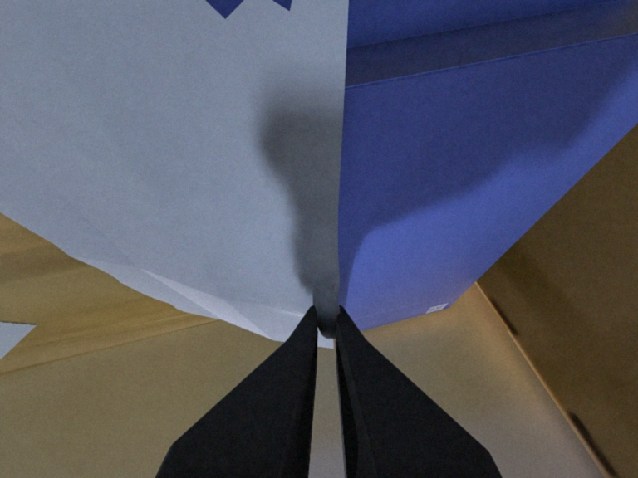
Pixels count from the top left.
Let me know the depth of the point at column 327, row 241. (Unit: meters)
~0.090 m
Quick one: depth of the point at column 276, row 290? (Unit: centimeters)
~12.4 cm
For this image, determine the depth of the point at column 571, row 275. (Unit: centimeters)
~22.9 cm
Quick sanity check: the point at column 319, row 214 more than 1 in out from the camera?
yes
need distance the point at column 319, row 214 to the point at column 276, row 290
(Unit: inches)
~2.3 in
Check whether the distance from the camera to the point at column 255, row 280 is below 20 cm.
yes
